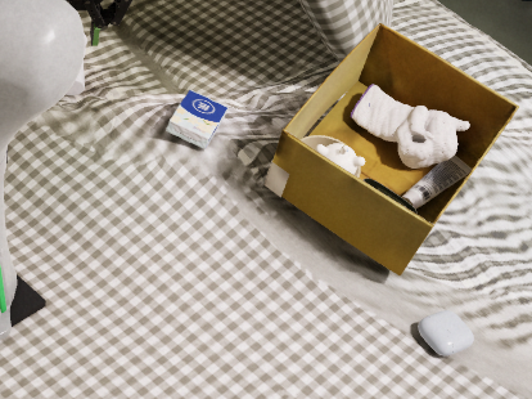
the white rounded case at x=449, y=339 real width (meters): 0.05
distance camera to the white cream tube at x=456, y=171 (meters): 1.38
